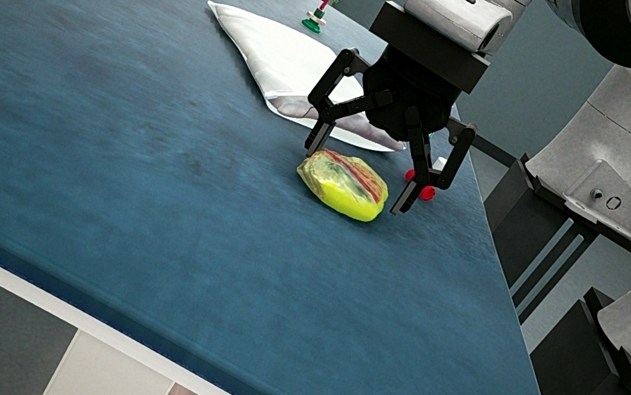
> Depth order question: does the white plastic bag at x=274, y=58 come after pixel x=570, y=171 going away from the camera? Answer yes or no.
no
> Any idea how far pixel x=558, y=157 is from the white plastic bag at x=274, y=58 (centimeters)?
Straight line: 55.3 cm.
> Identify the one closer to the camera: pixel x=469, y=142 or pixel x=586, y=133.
Pixel x=469, y=142 is closer to the camera.
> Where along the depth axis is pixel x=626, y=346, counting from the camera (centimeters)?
Maybe 69.8 cm.
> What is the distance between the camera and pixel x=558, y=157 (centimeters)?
115.0 cm, roughly.
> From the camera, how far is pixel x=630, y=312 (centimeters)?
The camera is 71.3 cm from pixel x=630, y=312.
